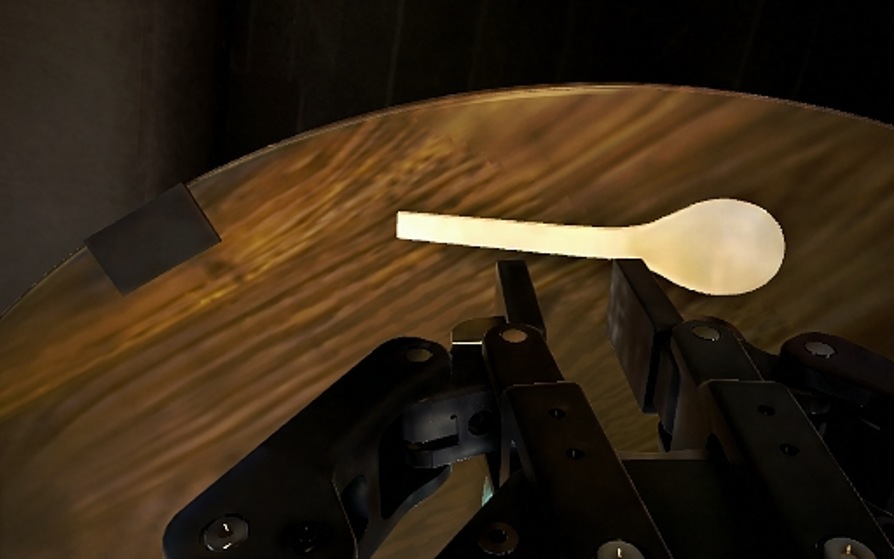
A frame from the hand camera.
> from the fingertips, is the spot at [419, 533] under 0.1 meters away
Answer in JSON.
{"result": false}
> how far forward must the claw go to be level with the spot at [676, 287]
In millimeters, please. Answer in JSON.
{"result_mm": 90}
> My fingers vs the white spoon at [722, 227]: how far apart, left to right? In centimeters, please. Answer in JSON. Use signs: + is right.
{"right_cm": 7.7}
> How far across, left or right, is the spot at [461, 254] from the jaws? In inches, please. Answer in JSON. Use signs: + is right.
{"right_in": -0.9}
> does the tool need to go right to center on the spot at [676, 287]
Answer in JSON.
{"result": true}
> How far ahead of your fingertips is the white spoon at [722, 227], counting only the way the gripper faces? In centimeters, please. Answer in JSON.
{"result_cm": 8.9}
